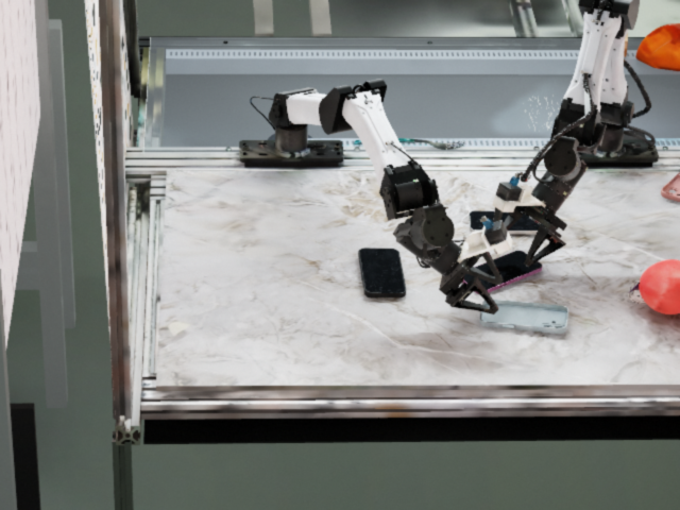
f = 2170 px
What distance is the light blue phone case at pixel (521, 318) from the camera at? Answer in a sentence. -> The depth at the light blue phone case at pixel (521, 318) is 3.75 meters.
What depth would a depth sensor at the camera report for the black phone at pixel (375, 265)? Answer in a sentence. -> In camera coordinates, the black phone at pixel (375, 265) has a depth of 3.87 meters.
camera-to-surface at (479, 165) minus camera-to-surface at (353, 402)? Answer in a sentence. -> How much farther the surface at (479, 165) is than the surface at (353, 402) from the camera: 0.64 meters.
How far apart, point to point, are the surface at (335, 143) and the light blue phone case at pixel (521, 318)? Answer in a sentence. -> The Euclidean distance from the surface at (335, 143) to the light blue phone case at pixel (521, 318) measures 0.65 meters.
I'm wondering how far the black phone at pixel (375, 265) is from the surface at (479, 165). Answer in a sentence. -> The surface at (479, 165) and the black phone at pixel (375, 265) sit about 0.44 meters from each other.
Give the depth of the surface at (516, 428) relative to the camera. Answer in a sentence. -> The depth of the surface at (516, 428) is 3.61 meters.
